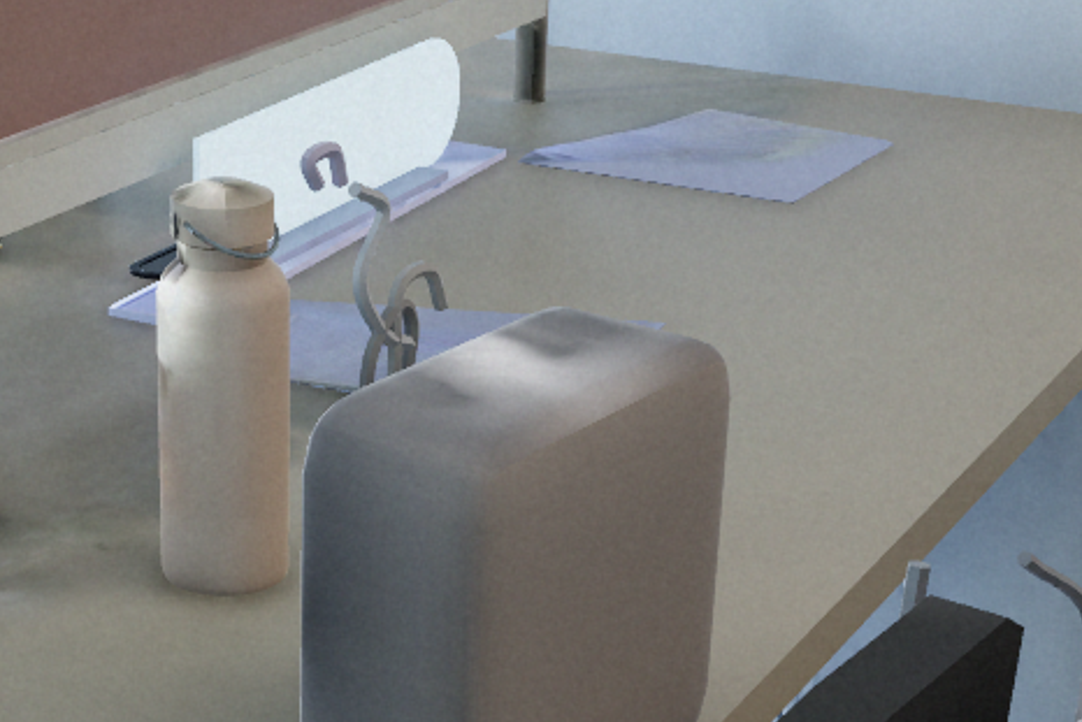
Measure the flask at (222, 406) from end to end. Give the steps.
True size ≈ 21.8 cm
Edges: (222, 176), (222, 596)
Apparent size = 596 − 176 = 420 px
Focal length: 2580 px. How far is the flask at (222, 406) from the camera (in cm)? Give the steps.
Depth = focal length × true size ÷ apparent size = 2580 × 21.8 ÷ 420 = 133.9 cm
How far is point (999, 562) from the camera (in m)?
2.419
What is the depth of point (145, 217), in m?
1.969
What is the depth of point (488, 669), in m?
1.031
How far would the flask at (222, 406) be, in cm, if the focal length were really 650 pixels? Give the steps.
Depth = focal length × true size ÷ apparent size = 650 × 21.8 ÷ 420 = 33.7 cm
